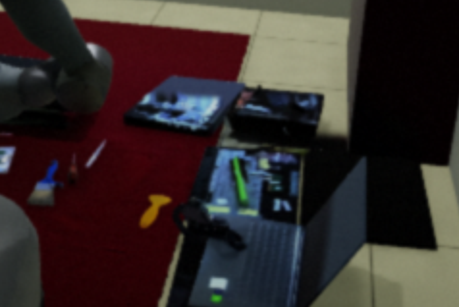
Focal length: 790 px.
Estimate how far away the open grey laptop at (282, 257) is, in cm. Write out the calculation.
True span ≈ 36.7 cm
Edge pixels: (191, 293), (366, 226)
Apparent span = √((366 - 191)² + (293 - 226)²) = 187 px
Distance from the camera = focal length × true span / apparent span = 790 × 36.7 / 187 = 155.0 cm
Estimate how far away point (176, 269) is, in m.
1.63
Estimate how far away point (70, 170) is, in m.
1.93
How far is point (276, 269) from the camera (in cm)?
160.7
